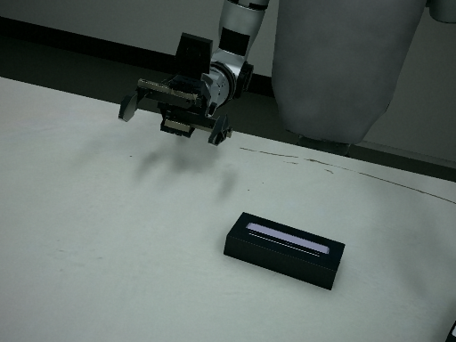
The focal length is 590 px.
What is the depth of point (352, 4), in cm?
82.0
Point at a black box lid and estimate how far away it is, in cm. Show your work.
Pixel: (288, 251)
Edge pixels: (229, 231), (338, 267)
Span in pixels = √((338 - 229)² + (267 - 231)²) = 115 px
Real span ≈ 11.0 cm
Distance = focal length × real span / span in pixels = 590 × 11.0 / 115 = 56.4 cm
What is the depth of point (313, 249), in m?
0.582
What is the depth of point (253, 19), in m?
0.891
